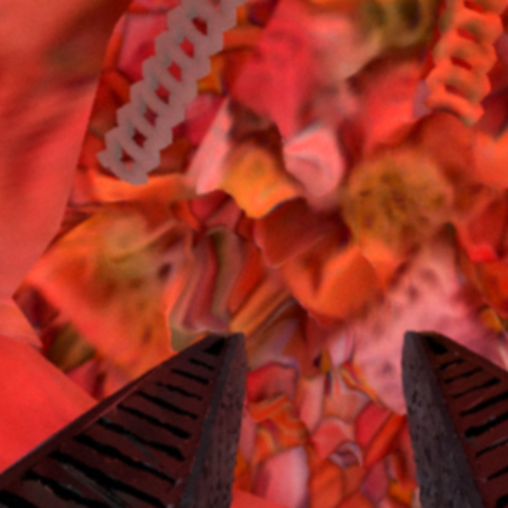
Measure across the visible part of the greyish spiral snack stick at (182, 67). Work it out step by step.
Physical size: about 1.2 cm
Opposite edges: (154, 53), (202, 78)
Size in pixels = sqrt((202 - 154)^2 + (78 - 53)^2) = 54 px
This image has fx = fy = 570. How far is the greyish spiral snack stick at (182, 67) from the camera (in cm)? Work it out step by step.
Distance = focal length * physical size / size in pixels = 570 * 1.2 / 54 = 12.7 cm
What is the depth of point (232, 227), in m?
0.150
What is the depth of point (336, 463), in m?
0.161
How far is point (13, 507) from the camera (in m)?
0.062
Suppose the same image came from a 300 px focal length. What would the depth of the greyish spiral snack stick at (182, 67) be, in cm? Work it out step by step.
Distance = focal length * physical size / size in pixels = 300 * 1.2 / 54 = 6.7 cm
